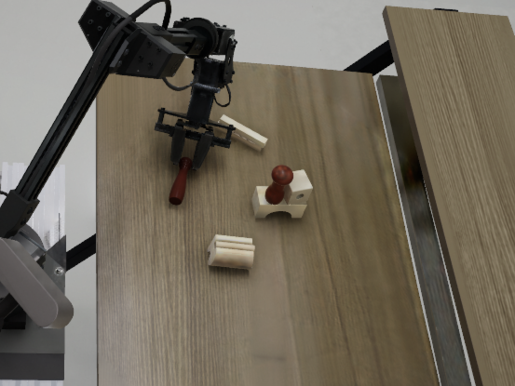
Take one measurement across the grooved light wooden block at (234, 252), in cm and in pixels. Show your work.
Physical size ~ 5.9 cm
Edges: (207, 249), (253, 254)
Size in pixels = sqrt((253 - 207)**2 + (254 - 249)**2) = 46 px
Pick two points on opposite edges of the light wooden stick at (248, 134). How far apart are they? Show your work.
Physical size ~ 7.1 cm
Edges: (219, 118), (265, 144)
Size in pixels = sqrt((265 - 219)**2 + (144 - 118)**2) = 53 px
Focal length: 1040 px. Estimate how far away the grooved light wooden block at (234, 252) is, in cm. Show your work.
Distance = focal length * physical size / size in pixels = 1040 * 5.9 / 46 = 133.4 cm
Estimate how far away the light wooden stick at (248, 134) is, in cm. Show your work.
Distance = focal length * physical size / size in pixels = 1040 * 7.1 / 53 = 139.3 cm
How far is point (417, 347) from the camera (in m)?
1.250
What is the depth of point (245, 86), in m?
1.459
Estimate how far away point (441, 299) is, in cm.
130.0
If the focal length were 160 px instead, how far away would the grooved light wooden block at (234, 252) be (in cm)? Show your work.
Distance = focal length * physical size / size in pixels = 160 * 5.9 / 46 = 20.5 cm
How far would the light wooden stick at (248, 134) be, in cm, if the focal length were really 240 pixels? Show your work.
Distance = focal length * physical size / size in pixels = 240 * 7.1 / 53 = 32.2 cm
